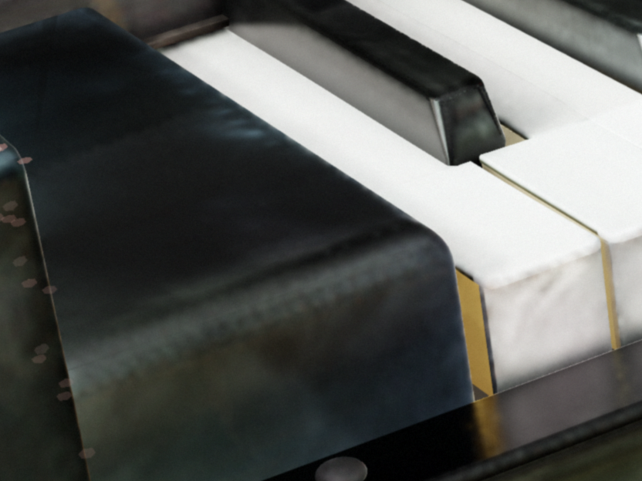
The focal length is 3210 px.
Estimate the camera's range to the spot at 350,469. Report lengths in m. Tell me briefly.
Answer: Around 0.507 m.
Give me the depth of the spot at 35,130. Report lengths in m. Tell me briefly.
Answer: 0.583 m.
Estimate how far from the lens the spot at 277,305 is. Report lengths in m. Tell me briefly.
Answer: Roughly 0.506 m.
The spot at 508,203 from the spot at 350,469, distance in m? Tell me briefly.
Answer: Roughly 0.065 m.
distance camera the spot at 594,244
Report lengths in m. Tell me briefly.
Answer: It's roughly 0.529 m from the lens.
Find the real distance, not the image one, between the spot at 35,130 and the spot at 594,244. Report lengths in m. Tell me briefly.
Answer: That's roughly 0.113 m.
Give me the depth of the spot at 508,203. Report lengths in m. Tell me briefly.
Answer: The spot at 508,203 sits about 0.549 m away.
camera to the spot at 282,119 distance pls
Report lengths in m. Tell me briefly.
Answer: Looks like 0.602 m.
